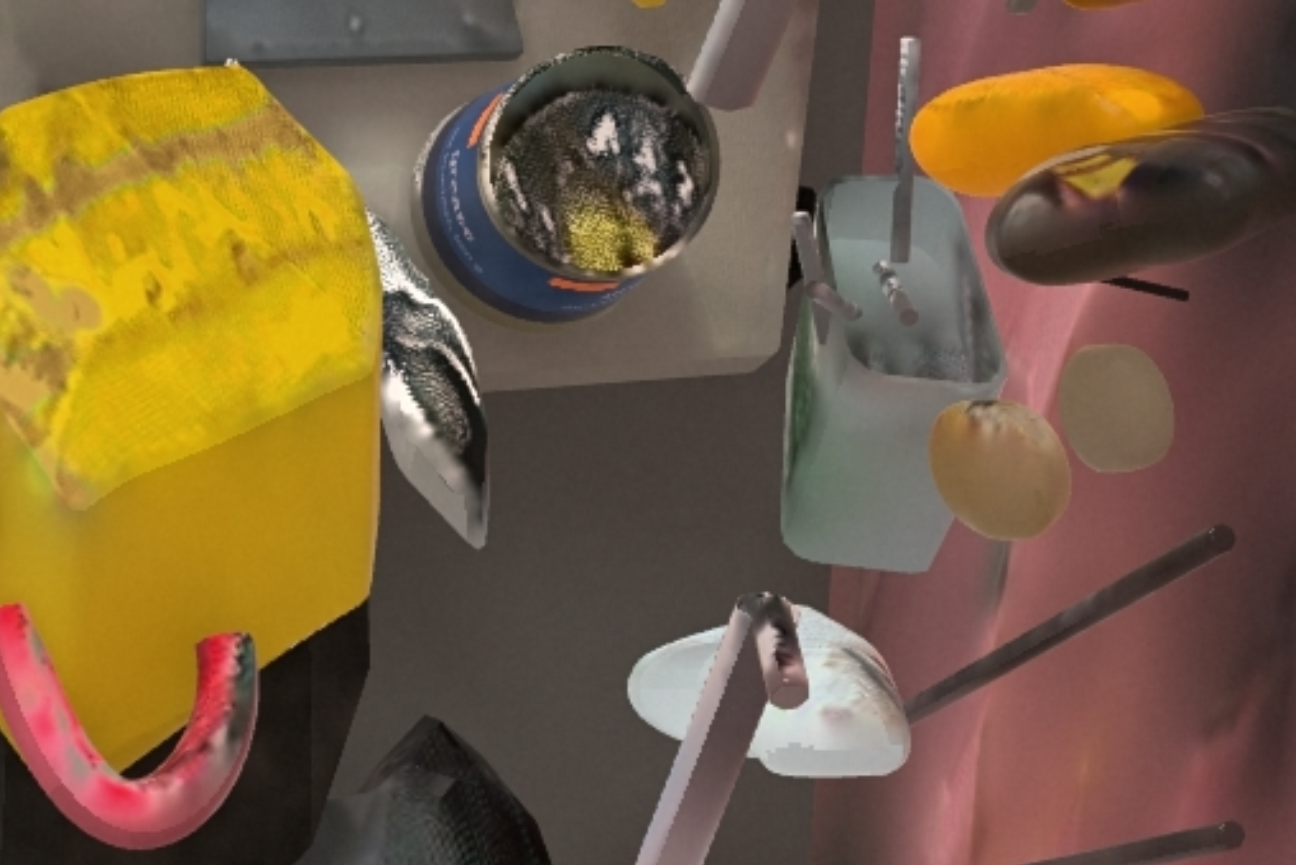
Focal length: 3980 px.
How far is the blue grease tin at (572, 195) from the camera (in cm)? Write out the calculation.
Real size ≈ 9.4 cm
Opposite edges: (500, 87), (634, 288)
Size in pixels = √((634 − 500)² + (288 − 87)²) = 242 px
Distance from the camera = focal length × real size / size in pixels = 3980 × 9.4 / 242 = 154.6 cm
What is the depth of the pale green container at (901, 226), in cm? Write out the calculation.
Real size ≈ 21.8 cm
Opposite edges: (889, 571), (908, 38)
Size in pixels = √((908 − 889)² + (571 − 38)²) = 533 px
Distance from the camera = focal length × real size / size in pixels = 3980 × 21.8 / 533 = 162.8 cm
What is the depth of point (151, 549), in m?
1.469
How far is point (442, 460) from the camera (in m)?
1.574
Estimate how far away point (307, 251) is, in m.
1.525
